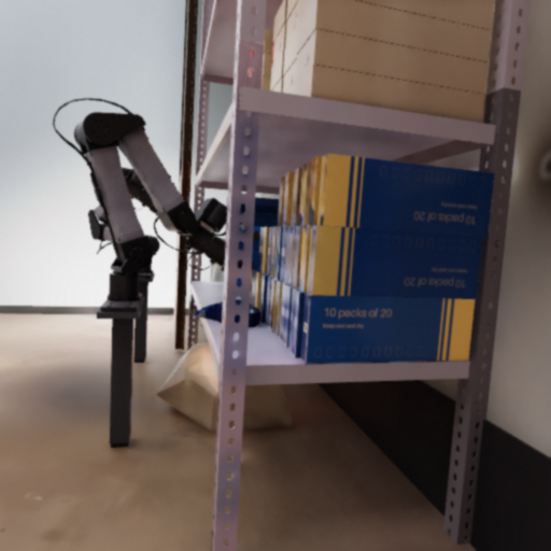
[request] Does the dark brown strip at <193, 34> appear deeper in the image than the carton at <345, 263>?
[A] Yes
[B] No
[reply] [A]
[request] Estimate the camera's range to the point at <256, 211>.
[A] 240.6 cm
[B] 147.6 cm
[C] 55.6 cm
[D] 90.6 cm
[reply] [B]
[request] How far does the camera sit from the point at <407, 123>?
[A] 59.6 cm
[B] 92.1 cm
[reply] [A]
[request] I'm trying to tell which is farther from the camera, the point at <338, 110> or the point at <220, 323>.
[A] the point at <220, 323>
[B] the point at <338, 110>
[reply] [A]
